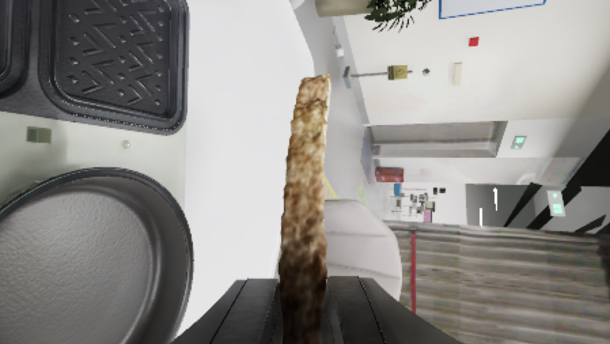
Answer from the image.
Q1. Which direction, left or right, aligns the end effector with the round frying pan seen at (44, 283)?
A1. Left

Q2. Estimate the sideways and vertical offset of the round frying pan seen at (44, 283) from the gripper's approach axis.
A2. Left 6.3 inches, down 1.6 inches

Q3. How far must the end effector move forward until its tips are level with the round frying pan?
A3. 3.7 inches

